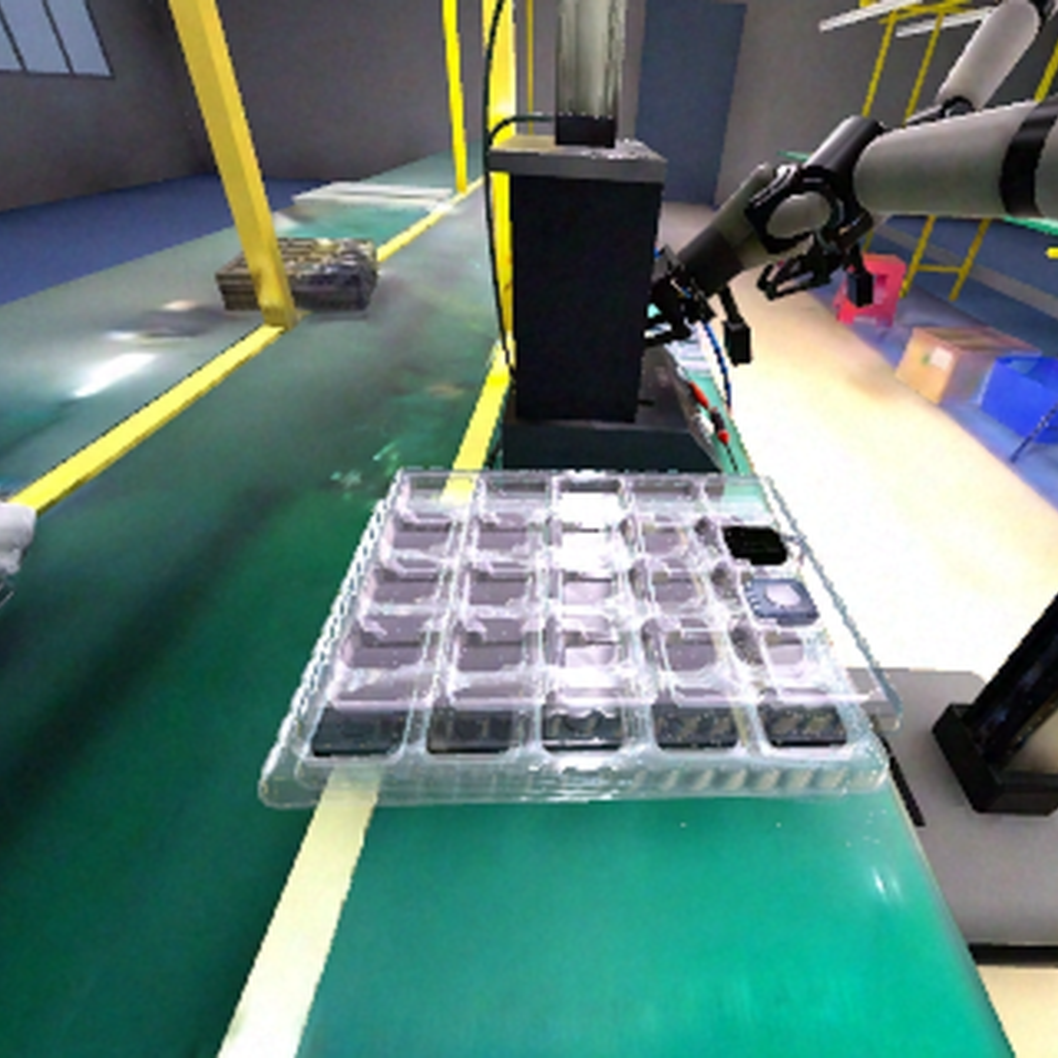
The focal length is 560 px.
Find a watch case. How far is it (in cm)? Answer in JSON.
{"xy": [788, 613], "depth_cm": 35.8}
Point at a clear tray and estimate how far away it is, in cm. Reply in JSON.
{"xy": [447, 563], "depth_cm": 37.3}
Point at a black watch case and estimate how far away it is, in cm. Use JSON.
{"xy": [762, 540], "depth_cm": 41.5}
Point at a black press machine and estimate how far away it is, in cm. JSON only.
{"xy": [633, 411], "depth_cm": 55.4}
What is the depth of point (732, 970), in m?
0.281
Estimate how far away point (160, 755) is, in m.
0.365
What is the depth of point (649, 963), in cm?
28.1
